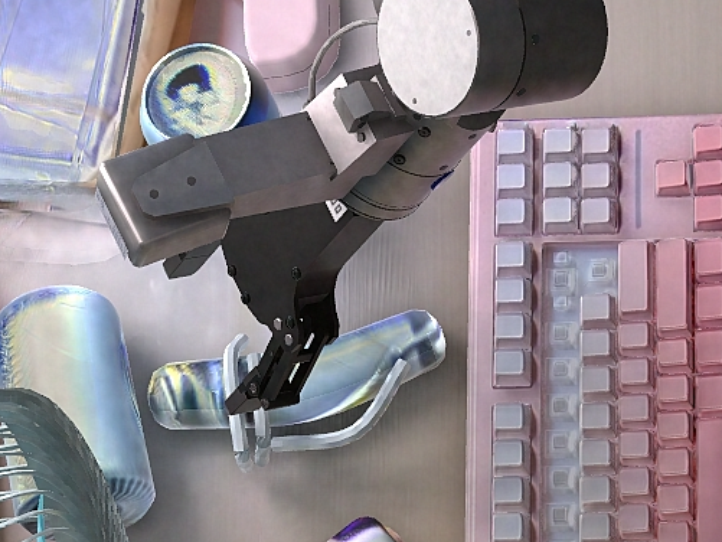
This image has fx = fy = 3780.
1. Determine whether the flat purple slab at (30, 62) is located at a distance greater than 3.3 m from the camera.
No.
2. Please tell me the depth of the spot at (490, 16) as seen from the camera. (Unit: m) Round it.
1.6
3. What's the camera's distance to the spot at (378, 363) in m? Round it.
1.9
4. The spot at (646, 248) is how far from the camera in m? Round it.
1.9
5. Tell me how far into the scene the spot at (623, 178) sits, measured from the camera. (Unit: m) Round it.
1.9
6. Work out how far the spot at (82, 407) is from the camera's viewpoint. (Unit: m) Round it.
1.9
